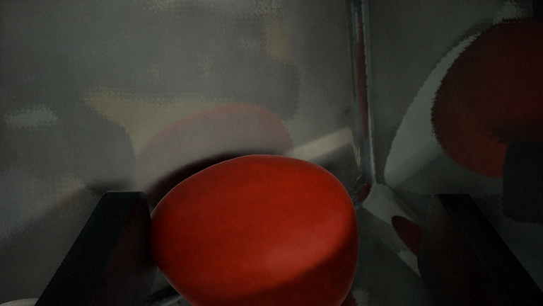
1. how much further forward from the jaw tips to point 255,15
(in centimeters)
1.6 centimeters.
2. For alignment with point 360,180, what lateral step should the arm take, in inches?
1.0 inches right.
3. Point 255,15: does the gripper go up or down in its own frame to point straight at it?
Up.
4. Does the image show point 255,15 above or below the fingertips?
Above.
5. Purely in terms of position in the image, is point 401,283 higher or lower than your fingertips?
Lower.
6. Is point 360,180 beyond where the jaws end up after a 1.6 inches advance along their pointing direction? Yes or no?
No.
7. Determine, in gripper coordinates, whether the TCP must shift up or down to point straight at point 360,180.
Down.
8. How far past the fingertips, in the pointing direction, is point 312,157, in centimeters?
2.4 centimeters.
